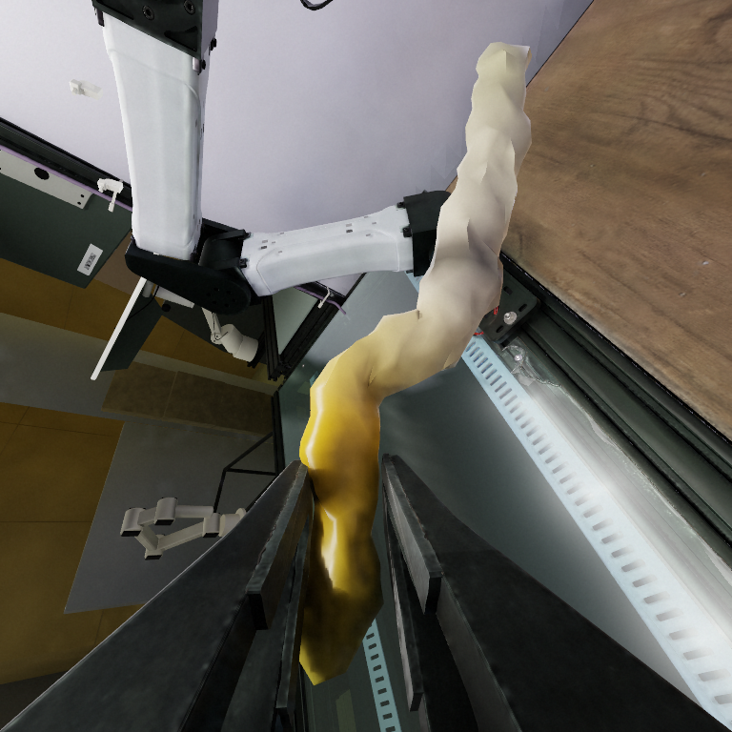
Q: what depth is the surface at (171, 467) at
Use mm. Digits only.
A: 1679
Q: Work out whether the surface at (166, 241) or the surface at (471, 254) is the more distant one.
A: surface at (166, 241)
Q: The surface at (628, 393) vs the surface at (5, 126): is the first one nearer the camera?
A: Yes
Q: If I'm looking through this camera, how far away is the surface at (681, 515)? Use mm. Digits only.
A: 244
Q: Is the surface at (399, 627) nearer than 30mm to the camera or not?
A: No
